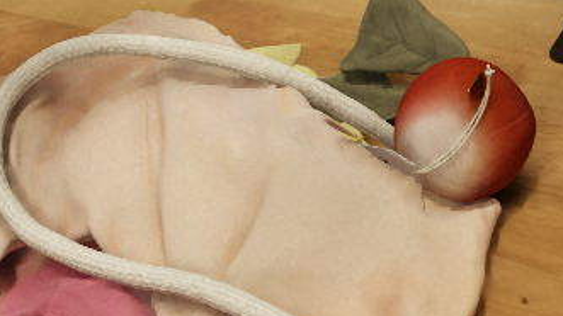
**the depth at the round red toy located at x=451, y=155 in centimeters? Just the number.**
56.4

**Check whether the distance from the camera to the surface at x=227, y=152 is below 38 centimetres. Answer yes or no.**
No

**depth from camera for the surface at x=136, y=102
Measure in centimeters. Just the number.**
61.0

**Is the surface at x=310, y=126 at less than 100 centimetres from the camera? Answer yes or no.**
Yes

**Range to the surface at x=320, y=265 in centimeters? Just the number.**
52.1

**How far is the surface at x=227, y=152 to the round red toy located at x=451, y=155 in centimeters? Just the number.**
11.9

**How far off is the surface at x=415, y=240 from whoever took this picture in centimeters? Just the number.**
53.8

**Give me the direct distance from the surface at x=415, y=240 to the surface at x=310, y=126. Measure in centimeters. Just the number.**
8.0

